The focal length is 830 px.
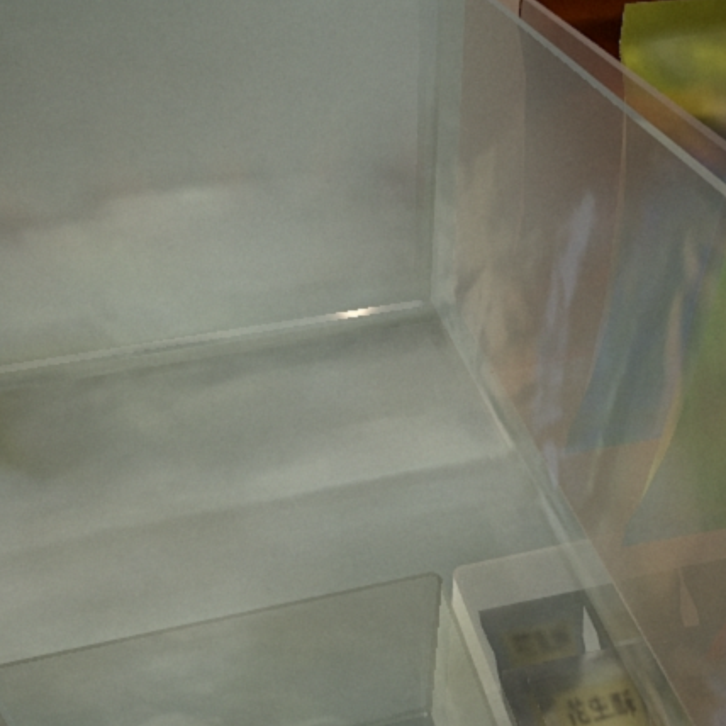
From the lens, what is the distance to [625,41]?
21.6cm

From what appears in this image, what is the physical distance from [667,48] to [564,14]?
48 mm

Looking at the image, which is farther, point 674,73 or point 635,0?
point 635,0

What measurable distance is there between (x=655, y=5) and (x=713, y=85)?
2.7cm

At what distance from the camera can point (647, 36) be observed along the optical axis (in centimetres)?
21.7

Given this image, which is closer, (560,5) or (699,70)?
(699,70)

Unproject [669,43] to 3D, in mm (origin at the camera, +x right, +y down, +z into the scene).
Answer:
(80, -84, 219)

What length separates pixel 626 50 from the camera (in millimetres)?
217

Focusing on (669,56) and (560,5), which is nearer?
(669,56)

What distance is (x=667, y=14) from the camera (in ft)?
0.704

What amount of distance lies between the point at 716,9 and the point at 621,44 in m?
0.026

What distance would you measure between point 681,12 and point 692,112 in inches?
0.99

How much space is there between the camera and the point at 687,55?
22.0cm

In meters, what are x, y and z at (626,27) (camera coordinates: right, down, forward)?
(0.068, -0.086, 0.214)

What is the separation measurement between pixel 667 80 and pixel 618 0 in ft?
0.175

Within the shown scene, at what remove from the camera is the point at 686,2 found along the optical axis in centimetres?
21.4

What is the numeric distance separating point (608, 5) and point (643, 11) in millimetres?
50

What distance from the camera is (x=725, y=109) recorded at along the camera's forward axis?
0.728 feet

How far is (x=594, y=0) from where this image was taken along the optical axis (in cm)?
25.6

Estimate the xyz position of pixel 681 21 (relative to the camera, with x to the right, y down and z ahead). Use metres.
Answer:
(0.083, -0.089, 0.216)

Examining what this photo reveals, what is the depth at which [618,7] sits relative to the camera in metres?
0.259
